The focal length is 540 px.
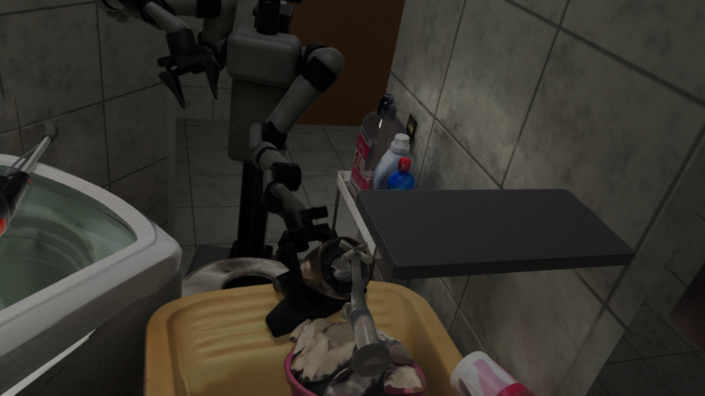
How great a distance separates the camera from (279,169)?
119.0 centimetres

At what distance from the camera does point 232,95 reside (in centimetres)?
159.9

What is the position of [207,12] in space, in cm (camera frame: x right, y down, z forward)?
(-38.4, -49.2, 144.1)

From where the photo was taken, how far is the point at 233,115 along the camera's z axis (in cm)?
162.9

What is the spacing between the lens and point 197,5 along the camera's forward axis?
4.667ft

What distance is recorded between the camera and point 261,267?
64.58 inches

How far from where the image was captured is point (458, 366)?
975mm

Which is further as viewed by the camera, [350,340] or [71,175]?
[71,175]

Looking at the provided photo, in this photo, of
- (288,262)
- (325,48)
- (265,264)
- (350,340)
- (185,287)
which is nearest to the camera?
(350,340)

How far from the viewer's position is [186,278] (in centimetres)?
161.3

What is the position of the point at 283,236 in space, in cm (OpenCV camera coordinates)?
(-14.1, 7.9, 111.9)

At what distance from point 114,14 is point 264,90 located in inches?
17.59

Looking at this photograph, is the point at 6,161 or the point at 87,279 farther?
the point at 6,161

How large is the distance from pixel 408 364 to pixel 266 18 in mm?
982

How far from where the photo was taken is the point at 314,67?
4.718 ft

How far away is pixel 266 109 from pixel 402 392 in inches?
37.88

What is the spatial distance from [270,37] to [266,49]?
3.8 cm

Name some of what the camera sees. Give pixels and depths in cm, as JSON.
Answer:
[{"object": "beige cloth", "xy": [319, 347], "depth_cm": 101.5}, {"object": "pale cloth", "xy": [401, 381], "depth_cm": 97.2}]
